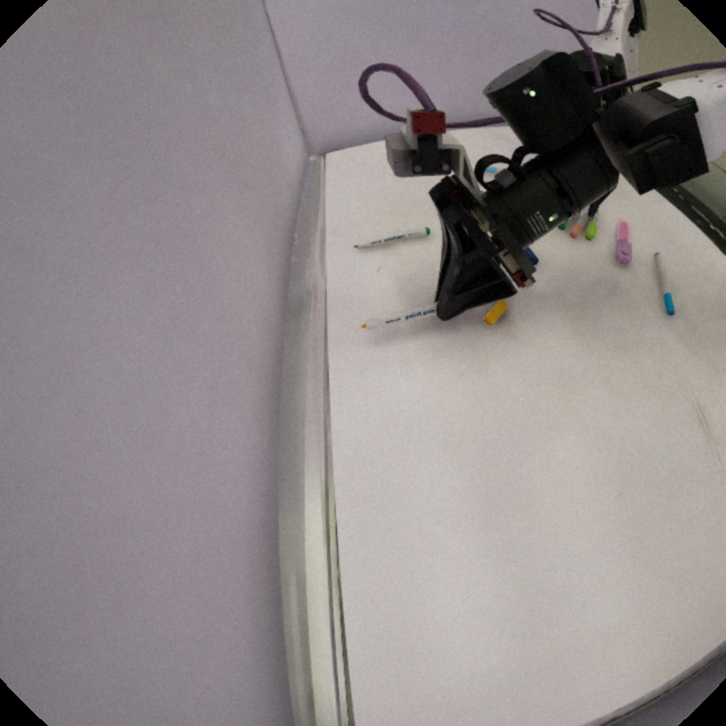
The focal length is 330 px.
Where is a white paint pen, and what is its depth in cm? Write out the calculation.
Location: (377, 321)
Endpoints: (360, 327), (436, 308)
Size in the image = sqrt((436 - 360)^2 + (327 - 308)^2) = 78 px
Actual size: about 7.6 cm
Distance = focal length * actual size / size in the image = 330 * 7.6 / 78 = 32.2 cm
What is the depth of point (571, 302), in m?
0.33
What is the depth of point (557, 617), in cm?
16.6
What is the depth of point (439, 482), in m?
0.25
